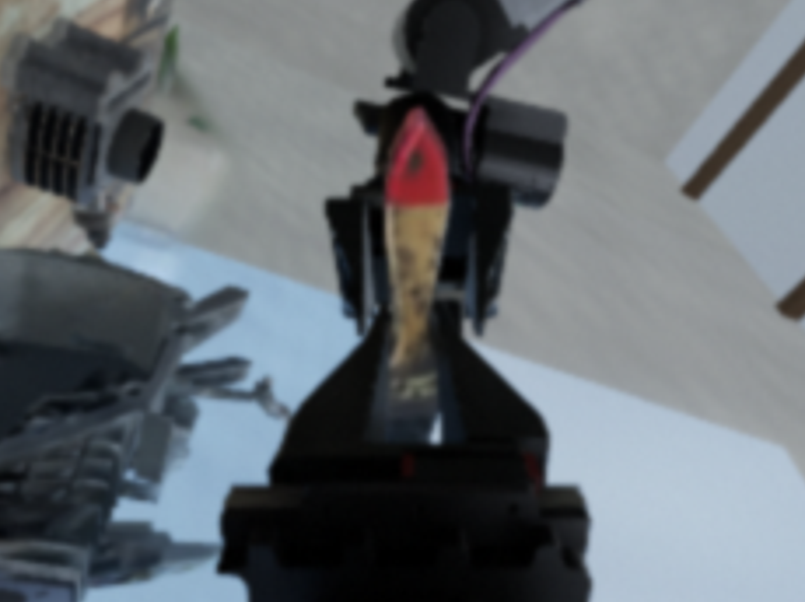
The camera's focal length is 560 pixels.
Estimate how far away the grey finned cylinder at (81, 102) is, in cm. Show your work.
Actual size ≈ 14.2 cm
Edges: (78, 24), (86, 206)
Size in the image = sqrt((86 - 78)^2 + (206 - 24)^2) = 182 px
Distance from the camera = focal length * actual size / size in the image = 560 * 14.2 / 182 = 43.7 cm
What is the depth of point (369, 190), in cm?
30.8
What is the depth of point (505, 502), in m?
0.119
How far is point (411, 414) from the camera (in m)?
0.233
